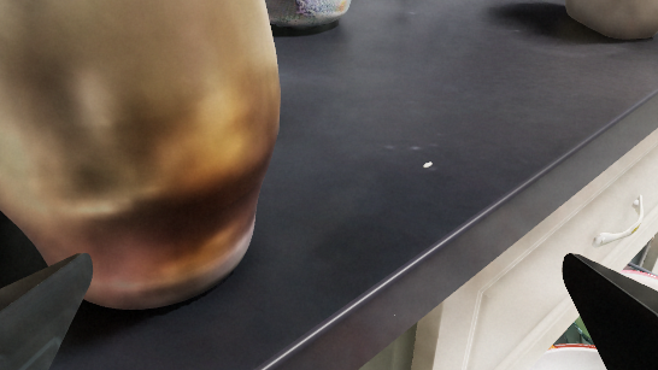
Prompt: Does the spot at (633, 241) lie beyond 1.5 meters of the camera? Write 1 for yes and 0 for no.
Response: 0

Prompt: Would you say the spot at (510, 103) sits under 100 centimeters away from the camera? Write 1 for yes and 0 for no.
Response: 1

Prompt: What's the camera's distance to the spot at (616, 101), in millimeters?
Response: 445 millimeters.

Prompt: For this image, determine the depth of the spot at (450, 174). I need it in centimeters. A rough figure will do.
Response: 35 centimeters.

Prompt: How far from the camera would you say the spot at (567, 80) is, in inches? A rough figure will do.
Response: 19 inches.

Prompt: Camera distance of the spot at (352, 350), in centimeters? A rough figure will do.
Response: 27 centimeters.

